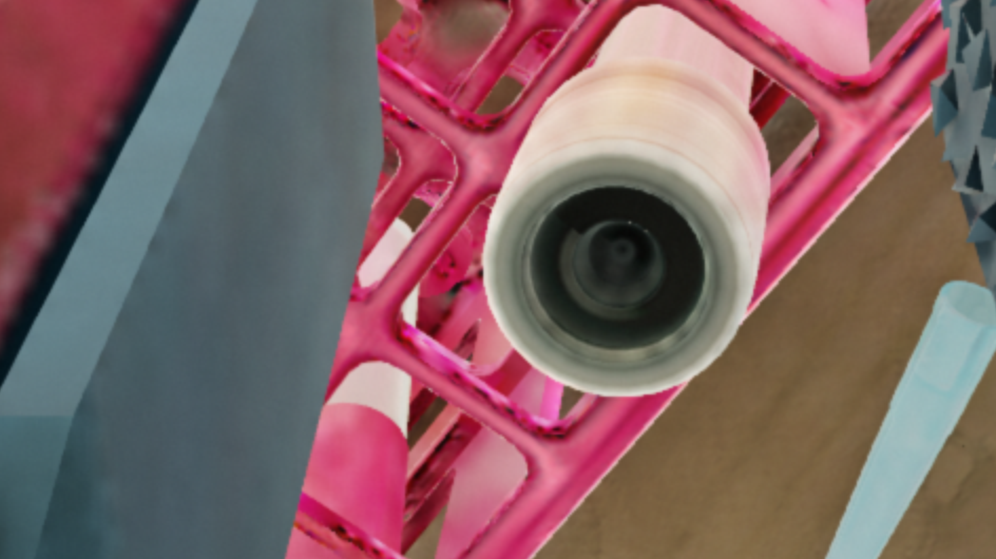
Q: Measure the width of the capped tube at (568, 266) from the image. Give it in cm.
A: 1.5 centimetres
